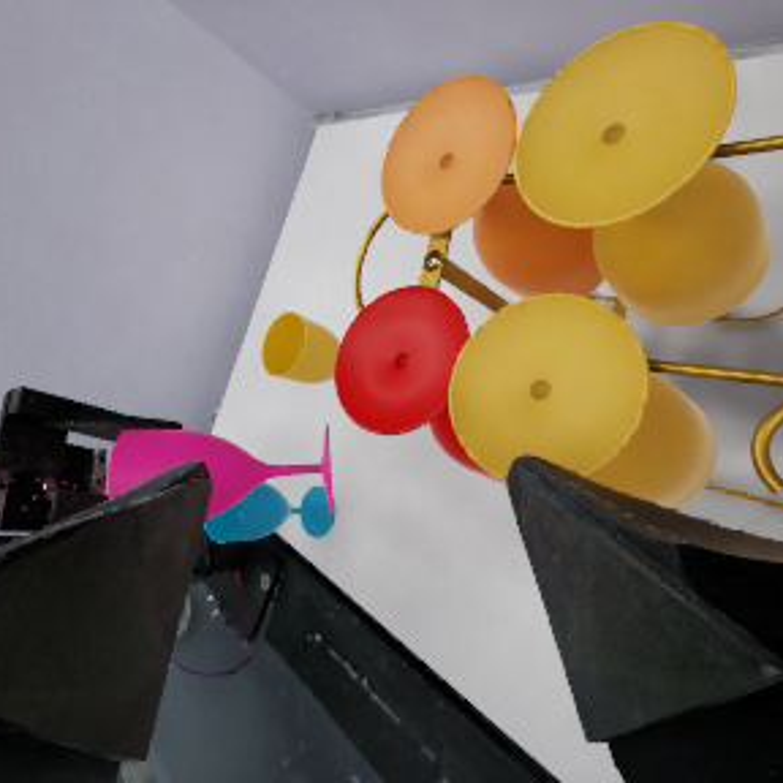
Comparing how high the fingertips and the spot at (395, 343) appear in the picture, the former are lower.
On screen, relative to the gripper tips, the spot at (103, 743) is lower.
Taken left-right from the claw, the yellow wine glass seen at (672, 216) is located 14.7 cm to the right.
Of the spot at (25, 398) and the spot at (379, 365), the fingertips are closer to the spot at (379, 365).
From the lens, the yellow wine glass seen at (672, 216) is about 22.4 cm away.
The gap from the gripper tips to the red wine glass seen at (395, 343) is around 11.0 cm.
